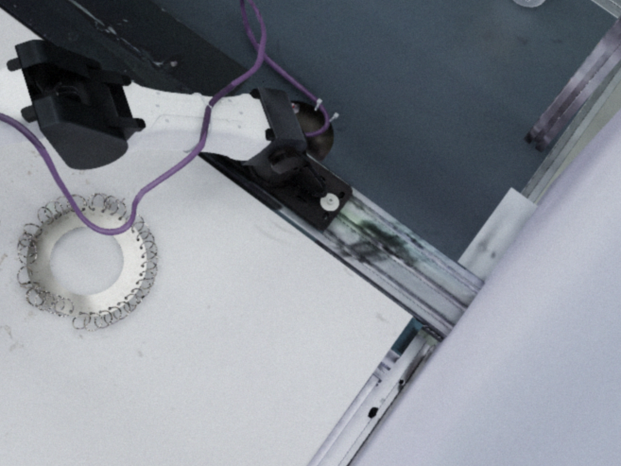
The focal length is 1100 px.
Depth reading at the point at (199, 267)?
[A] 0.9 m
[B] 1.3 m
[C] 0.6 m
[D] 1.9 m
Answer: B
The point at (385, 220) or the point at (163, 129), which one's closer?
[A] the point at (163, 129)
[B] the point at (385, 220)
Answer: A
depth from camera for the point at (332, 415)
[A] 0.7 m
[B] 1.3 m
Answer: B
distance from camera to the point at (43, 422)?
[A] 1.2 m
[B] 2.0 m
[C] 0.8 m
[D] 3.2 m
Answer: A
